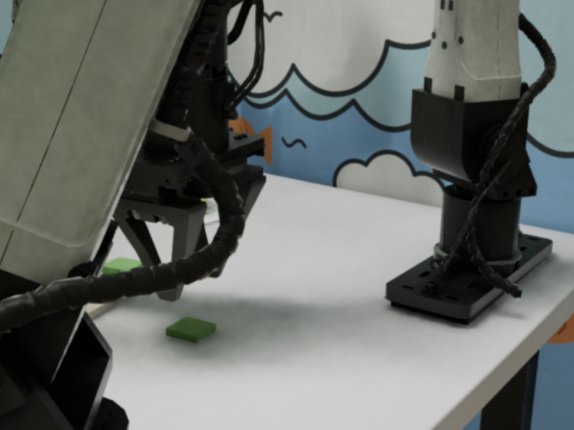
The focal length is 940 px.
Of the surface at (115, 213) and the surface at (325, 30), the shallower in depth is the surface at (115, 213).
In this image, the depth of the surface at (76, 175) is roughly 31.8 centimeters.
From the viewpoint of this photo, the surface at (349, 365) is 60.8 centimeters away.
